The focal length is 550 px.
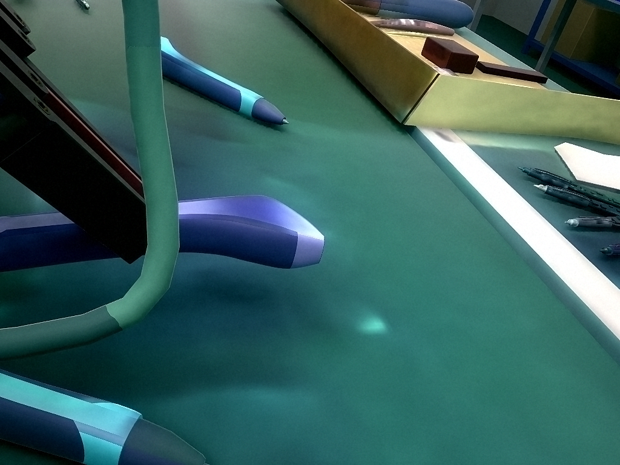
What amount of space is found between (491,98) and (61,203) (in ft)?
1.40

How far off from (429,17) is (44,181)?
820 mm

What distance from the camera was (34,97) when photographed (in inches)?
6.07

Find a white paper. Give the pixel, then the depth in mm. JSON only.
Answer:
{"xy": [589, 160], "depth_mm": 534}

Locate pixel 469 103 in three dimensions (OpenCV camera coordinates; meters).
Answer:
(0.147, -0.119, 0.512)

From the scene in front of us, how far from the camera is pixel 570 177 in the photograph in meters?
0.50

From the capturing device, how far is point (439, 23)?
0.90 m

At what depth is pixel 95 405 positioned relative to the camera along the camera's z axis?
18.9cm

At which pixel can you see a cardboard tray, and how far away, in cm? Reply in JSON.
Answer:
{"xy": [410, 98], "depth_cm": 50.5}

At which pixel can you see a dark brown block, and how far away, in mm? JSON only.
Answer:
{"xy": [432, 47], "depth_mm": 708}

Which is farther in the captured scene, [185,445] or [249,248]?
[249,248]

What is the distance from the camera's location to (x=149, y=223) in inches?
5.59

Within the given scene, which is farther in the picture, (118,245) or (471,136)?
(471,136)

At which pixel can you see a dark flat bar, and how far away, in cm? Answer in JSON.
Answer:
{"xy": [487, 66], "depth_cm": 72.9}

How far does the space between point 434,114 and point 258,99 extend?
0.541ft

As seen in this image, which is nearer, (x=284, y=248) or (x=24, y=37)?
(x=24, y=37)

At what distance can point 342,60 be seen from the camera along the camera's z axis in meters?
0.63

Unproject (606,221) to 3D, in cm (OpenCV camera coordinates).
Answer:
(22.2, -0.8, 41.6)

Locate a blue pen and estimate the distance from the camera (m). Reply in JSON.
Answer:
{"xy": [209, 88], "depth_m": 0.472}

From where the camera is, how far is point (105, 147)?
0.727ft

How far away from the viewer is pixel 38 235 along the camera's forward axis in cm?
21.2

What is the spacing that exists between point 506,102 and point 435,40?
0.728ft
